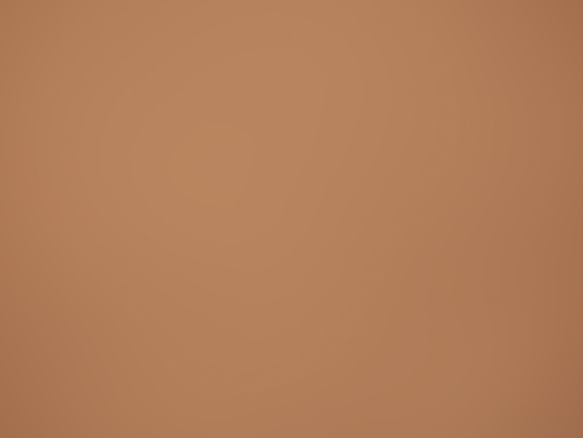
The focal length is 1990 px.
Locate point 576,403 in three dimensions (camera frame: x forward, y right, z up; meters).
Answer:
(1.003, 0.143, -0.093)

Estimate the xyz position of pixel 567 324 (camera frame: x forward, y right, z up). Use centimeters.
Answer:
(96.4, 13.3, -5.1)

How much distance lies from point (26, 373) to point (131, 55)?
145mm

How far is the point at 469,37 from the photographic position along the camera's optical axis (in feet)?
2.709

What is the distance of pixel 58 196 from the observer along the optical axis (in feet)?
2.502

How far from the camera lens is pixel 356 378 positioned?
2.974 ft

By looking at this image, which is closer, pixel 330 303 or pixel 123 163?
pixel 123 163

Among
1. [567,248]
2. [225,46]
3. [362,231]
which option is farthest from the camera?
[567,248]

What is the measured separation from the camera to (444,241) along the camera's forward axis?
0.887 meters

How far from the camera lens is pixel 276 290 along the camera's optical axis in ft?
2.787

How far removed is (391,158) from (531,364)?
17.5 cm

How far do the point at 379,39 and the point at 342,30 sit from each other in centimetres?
2.0

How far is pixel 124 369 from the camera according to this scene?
0.830 m

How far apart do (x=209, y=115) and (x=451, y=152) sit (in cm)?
12.9

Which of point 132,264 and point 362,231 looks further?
point 362,231

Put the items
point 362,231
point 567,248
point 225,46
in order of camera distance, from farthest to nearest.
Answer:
point 567,248 > point 362,231 > point 225,46

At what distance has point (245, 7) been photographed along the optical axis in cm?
75.8

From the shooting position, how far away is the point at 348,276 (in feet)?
2.845

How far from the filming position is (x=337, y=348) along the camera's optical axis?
889 millimetres

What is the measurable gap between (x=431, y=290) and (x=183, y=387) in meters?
0.125

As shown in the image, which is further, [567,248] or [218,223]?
[567,248]

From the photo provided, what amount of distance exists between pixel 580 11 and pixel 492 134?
0.212 ft

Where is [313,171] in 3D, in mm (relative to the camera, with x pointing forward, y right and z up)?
(822, 9, 19)
